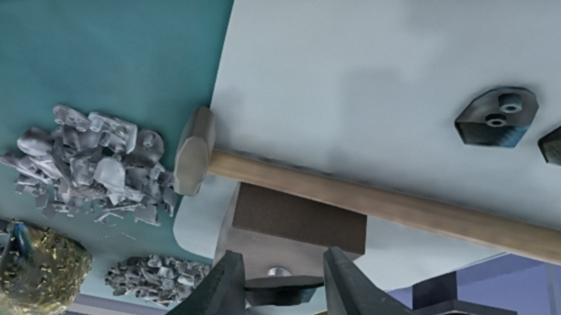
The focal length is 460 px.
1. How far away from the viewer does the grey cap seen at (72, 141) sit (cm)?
Around 25.6 centimetres.
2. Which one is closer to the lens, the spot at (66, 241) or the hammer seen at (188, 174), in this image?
The hammer seen at (188, 174) is the nearer one.
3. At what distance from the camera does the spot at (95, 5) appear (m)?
About 0.172 metres from the camera.
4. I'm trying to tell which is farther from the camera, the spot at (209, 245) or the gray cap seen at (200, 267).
Probably the gray cap seen at (200, 267).
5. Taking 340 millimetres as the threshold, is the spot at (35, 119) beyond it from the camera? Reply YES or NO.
NO
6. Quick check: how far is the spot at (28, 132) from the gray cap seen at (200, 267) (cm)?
That's roughly 28.3 centimetres.
